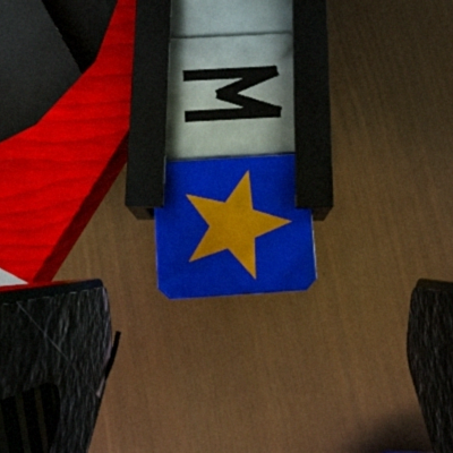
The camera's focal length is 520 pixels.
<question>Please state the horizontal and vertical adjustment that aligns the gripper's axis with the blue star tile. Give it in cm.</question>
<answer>left: 1.3 centimetres / up: 1.0 centimetres</answer>
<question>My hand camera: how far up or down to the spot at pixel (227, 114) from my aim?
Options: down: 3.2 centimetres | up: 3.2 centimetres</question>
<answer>up: 3.2 centimetres</answer>
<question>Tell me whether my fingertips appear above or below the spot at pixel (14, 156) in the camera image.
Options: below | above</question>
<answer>below</answer>
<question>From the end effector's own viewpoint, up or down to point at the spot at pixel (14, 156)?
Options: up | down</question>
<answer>up</answer>
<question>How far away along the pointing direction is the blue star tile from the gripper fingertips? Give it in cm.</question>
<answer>2.1 centimetres</answer>
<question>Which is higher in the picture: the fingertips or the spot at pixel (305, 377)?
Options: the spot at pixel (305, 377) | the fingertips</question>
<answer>the fingertips</answer>
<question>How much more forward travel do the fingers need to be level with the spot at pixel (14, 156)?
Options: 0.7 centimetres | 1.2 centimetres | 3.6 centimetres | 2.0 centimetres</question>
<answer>3.6 centimetres</answer>
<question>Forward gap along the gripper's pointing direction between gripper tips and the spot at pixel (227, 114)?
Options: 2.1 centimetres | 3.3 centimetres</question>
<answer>3.3 centimetres</answer>
